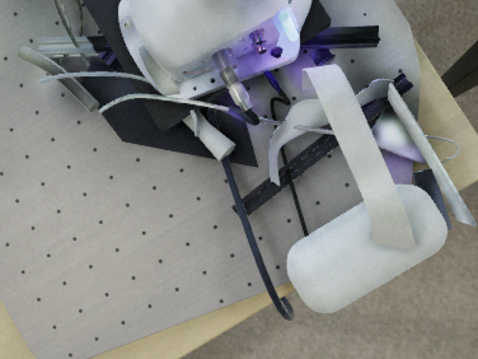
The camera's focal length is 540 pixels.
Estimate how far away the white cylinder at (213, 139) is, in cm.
64.3
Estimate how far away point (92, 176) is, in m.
0.679
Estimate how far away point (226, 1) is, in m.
0.495
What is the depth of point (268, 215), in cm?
65.5
